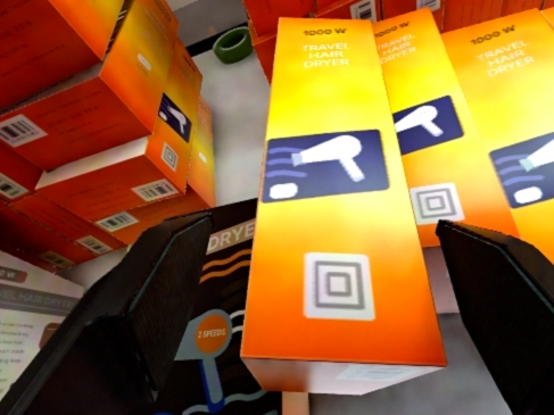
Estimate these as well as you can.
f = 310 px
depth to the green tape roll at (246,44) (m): 0.483
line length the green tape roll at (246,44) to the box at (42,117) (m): 0.331
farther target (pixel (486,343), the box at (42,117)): box at (42,117)
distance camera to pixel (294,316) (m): 0.087
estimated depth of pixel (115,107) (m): 0.233
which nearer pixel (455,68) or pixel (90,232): pixel (455,68)
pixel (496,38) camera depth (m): 0.180
